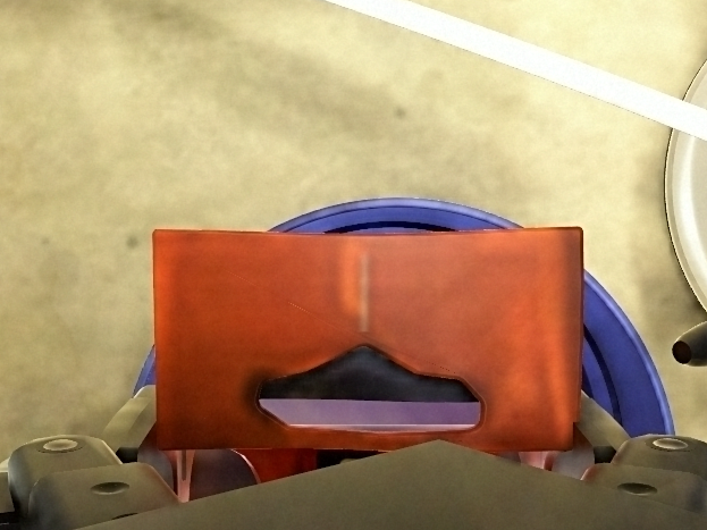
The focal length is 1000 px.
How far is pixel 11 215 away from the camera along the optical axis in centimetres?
24.1

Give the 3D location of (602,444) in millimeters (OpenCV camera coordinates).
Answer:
(31, 23, 127)

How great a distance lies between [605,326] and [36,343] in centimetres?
13.2

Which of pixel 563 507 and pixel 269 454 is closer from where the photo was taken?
pixel 563 507

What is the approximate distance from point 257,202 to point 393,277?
0.110m

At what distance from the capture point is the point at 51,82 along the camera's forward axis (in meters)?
0.241

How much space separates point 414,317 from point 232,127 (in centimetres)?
11.8

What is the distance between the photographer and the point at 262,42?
0.241m

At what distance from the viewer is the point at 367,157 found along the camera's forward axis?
24.1 cm

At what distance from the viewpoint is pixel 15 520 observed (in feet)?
0.365

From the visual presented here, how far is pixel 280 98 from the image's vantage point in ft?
0.791

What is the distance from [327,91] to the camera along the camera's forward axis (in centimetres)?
24.1

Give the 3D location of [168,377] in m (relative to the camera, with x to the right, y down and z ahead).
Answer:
(-0.025, 0.015, 0.137)

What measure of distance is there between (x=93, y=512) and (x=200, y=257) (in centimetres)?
5.6

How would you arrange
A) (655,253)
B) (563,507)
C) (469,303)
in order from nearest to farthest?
(563,507) → (469,303) → (655,253)

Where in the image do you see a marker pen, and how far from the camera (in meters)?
[697,347], 0.154 meters

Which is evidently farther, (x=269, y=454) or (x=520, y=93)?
(x=520, y=93)

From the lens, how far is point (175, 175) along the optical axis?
24.1 centimetres
